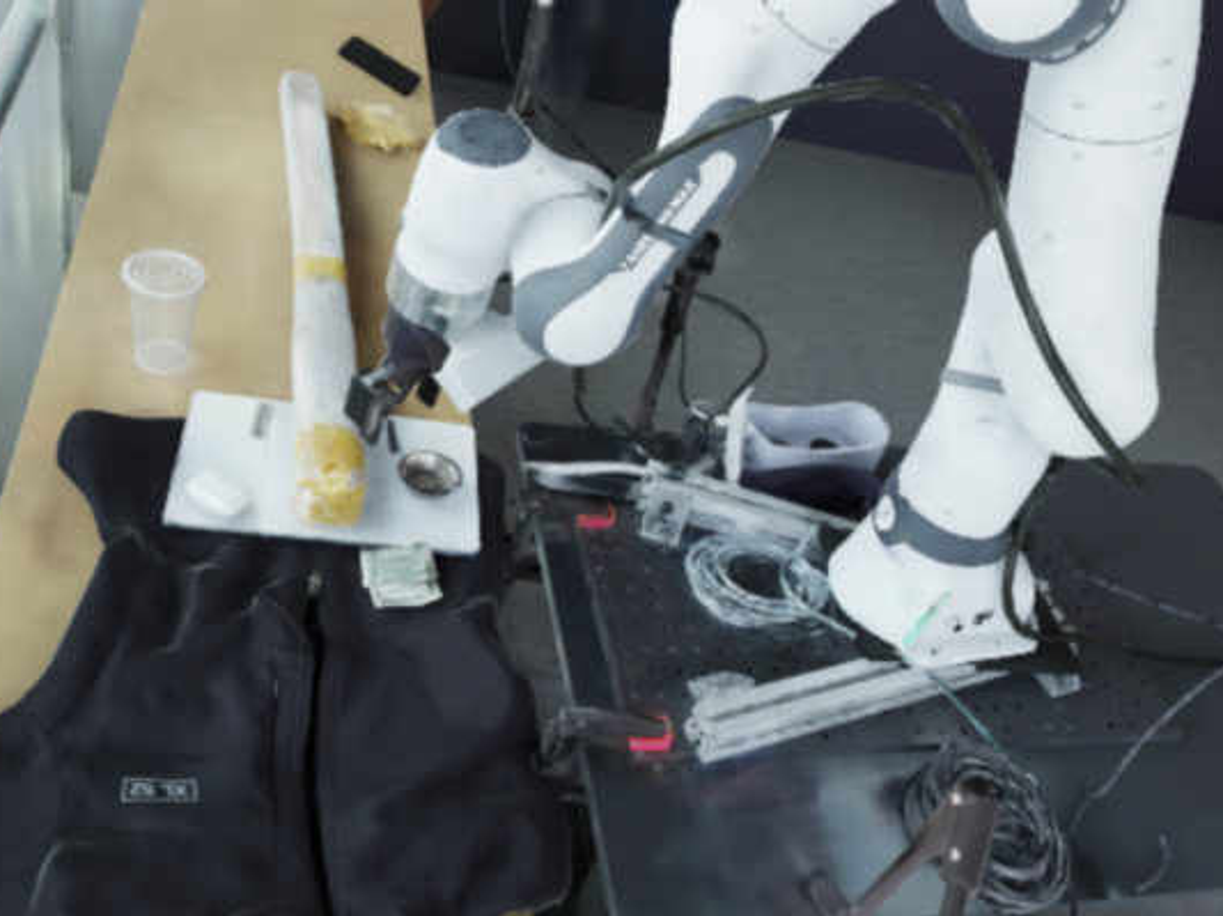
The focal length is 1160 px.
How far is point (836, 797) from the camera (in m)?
1.037
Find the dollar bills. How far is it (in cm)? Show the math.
Position in the image: (400, 568)
Opposite edges: (362, 580), (435, 569)
Span in the image = √((435 - 362)² + (580 - 569)²) = 74 px
Real span ≈ 7.0 cm
Depth = focal length · real span / span in the image = 1160 · 7.0 / 74 = 109.7 cm
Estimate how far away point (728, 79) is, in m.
0.787
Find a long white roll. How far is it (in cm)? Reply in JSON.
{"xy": [320, 492], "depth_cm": 109.2}
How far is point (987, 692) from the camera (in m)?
1.168
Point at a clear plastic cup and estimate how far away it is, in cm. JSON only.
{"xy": [152, 336], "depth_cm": 122.0}
